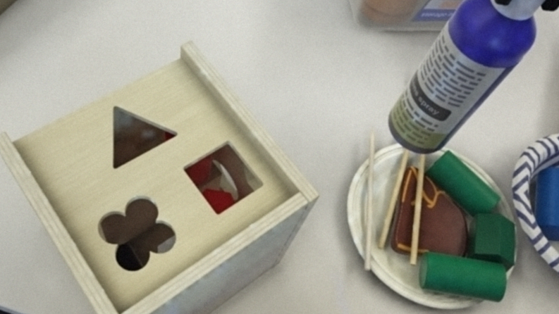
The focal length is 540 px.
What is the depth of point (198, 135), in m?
0.335
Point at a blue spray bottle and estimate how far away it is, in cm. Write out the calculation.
Position in the image: (446, 87)
Edge pixels: (436, 38), (499, 84)
Size in pixels = sqrt((499 - 436)^2 + (84 - 38)^2) = 78 px
True size ≈ 4.7 cm
Distance = focal length * true size / size in pixels = 540 * 4.7 / 78 = 32.5 cm
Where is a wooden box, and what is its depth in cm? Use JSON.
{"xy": [218, 279], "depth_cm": 31.4}
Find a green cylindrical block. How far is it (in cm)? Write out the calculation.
Position in the image: (489, 281)
Edge pixels: (459, 295), (466, 257)
Size in pixels = sqrt((466 - 459)^2 + (295 - 257)^2) = 39 px
True size ≈ 2.9 cm
Distance = focal length * true size / size in pixels = 540 * 2.9 / 39 = 40.2 cm
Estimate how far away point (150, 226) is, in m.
0.421
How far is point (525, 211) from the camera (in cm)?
44.2
